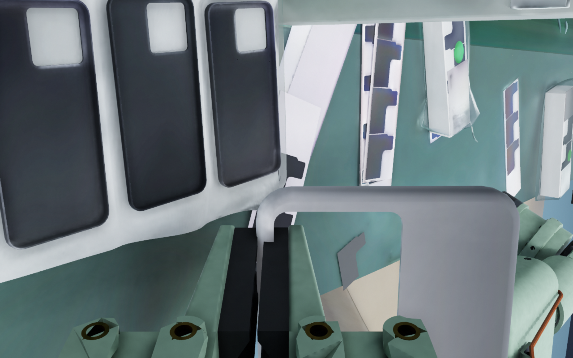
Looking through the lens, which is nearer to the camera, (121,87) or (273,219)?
(273,219)

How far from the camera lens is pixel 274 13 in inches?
22.26

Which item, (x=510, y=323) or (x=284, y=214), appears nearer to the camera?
(x=510, y=323)

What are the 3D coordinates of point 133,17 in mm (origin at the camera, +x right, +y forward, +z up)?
(-120, 448, 126)

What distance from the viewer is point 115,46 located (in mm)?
440

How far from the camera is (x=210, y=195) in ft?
1.780

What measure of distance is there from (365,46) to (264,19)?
0.832 ft

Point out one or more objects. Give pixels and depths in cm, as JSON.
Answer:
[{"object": "sticker strip", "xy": [512, 114], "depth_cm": 123.3}, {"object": "black phone case", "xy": [244, 121], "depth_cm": 56.0}, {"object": "sticker strips", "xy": [384, 45], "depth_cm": 80.6}]

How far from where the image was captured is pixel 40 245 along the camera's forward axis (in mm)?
419

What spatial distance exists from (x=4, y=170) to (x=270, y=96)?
0.271 m

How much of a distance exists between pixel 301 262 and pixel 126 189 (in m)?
0.342

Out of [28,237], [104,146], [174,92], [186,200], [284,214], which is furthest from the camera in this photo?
[284,214]

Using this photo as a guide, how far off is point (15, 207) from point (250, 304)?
31.1 centimetres

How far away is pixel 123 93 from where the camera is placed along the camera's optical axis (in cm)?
45.2

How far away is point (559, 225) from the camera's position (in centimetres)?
54.1

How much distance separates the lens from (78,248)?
0.441 m

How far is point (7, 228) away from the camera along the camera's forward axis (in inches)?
15.61

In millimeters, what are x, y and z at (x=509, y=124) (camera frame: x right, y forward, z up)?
(479, 1228, 117)
